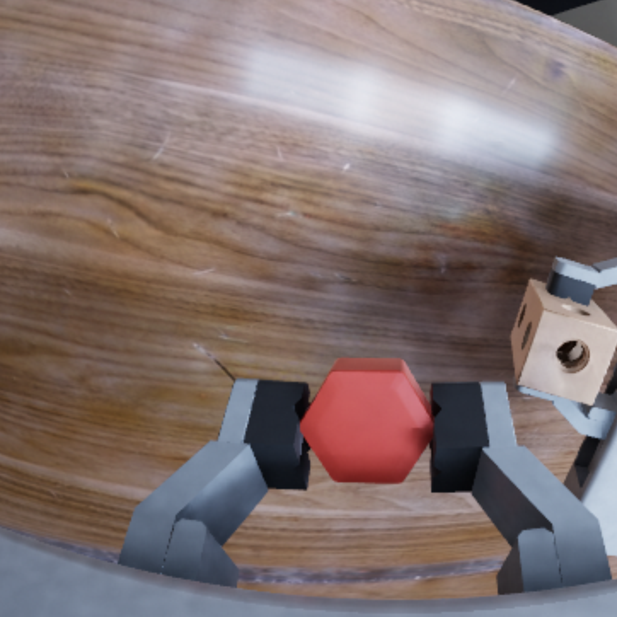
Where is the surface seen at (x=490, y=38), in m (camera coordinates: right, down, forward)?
(0.111, -0.170, 0.269)

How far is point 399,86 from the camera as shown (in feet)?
0.907

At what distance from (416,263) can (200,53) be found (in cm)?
18.6

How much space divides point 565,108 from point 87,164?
31.2 cm

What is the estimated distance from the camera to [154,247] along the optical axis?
29.6cm

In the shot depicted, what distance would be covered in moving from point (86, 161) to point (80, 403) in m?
0.162

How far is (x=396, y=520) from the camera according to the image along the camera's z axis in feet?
1.280

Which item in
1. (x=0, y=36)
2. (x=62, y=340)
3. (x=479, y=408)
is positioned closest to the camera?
(x=479, y=408)

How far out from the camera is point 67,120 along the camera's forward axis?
0.869ft

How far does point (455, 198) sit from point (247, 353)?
0.546 feet

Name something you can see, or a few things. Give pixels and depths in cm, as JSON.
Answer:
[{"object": "red hexagonal block", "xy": [380, 404], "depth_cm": 9.1}, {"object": "wooden block", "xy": [566, 331], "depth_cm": 15.5}]

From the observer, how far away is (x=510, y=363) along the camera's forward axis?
1.150 ft

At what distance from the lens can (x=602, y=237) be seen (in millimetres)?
325

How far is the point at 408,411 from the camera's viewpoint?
9.0 cm

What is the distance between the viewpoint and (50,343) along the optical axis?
0.310 metres

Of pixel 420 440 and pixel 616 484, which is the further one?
pixel 616 484

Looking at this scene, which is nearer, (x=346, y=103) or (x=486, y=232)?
(x=346, y=103)

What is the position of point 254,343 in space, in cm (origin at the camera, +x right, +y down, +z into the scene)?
(-3.5, 2.3, 32.3)
